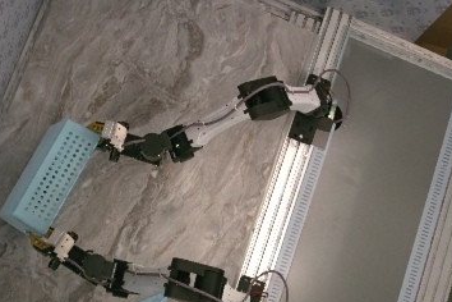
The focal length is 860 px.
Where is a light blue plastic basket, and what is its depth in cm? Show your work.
Pixel: (50, 151)
Edge pixels: (19, 228), (80, 124)
Size in the image = sqrt((80 - 19)^2 + (228 - 124)^2) = 121 px
True size: about 29.3 cm
Depth = focal length * true size / size in the image = 860 * 29.3 / 121 = 208.2 cm
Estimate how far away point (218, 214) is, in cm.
234.0
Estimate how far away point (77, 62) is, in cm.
232.0
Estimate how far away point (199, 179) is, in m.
2.344
